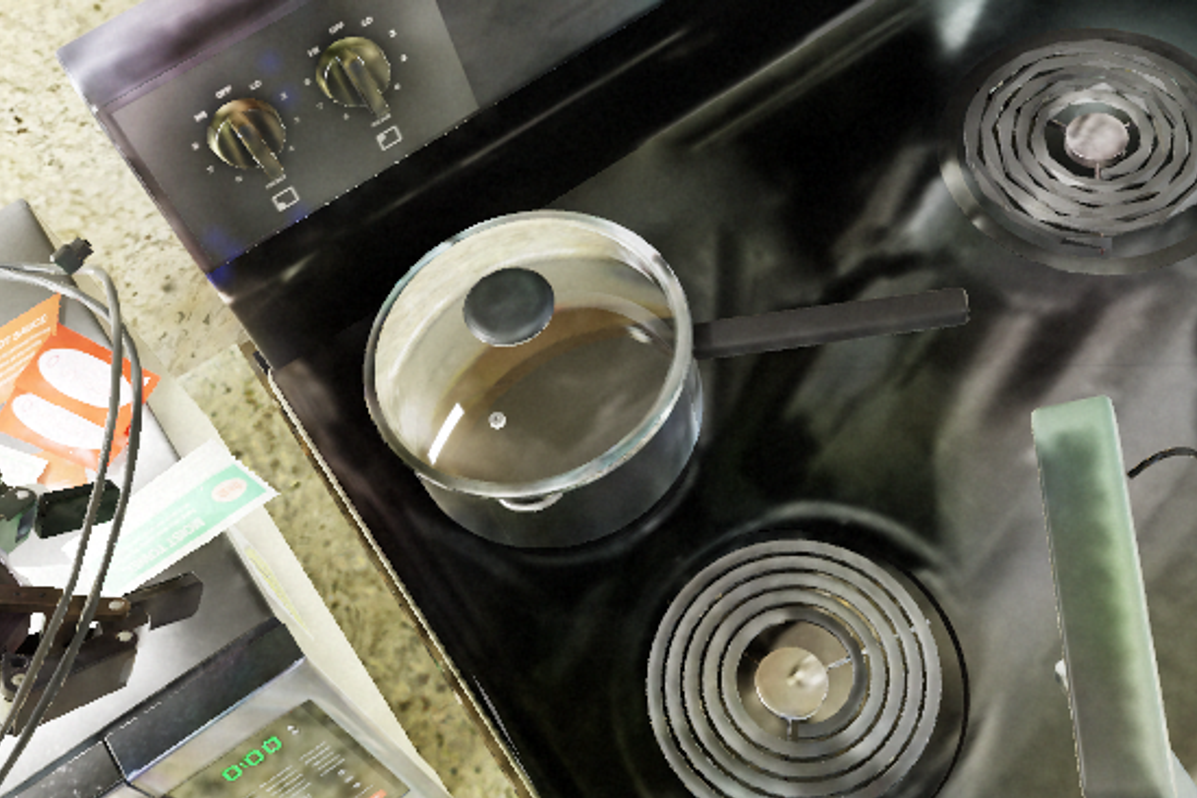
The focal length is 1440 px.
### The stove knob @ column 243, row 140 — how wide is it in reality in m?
0.044 m

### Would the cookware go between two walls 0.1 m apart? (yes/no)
No

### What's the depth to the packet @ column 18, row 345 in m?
0.761 m

